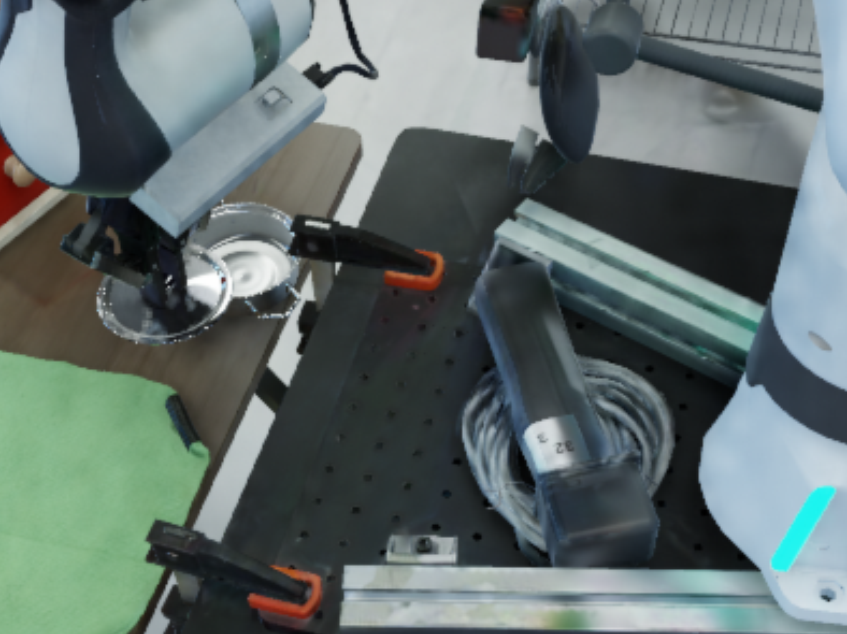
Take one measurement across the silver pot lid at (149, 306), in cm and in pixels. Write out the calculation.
Real size ≈ 9.6 cm
Edges: (105, 322), (231, 277)
Size in pixels = √((231 − 105)² + (322 − 277)²) = 134 px
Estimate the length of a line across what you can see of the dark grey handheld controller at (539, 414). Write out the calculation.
Real size ≈ 12.7 cm
Edges: (464, 411), (672, 420)
Size in pixels = √((672 − 464)² + (420 − 411)²) = 208 px
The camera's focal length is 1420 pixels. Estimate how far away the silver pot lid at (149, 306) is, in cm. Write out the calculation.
Distance = focal length × real size / size in pixels = 1420 × 9.6 / 134 = 101.7 cm
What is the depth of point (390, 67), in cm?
231.5
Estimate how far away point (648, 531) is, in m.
0.771
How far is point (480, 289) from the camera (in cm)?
88.8
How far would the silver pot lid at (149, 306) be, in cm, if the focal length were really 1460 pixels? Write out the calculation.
Distance = focal length × real size / size in pixels = 1460 × 9.6 / 134 = 104.6 cm
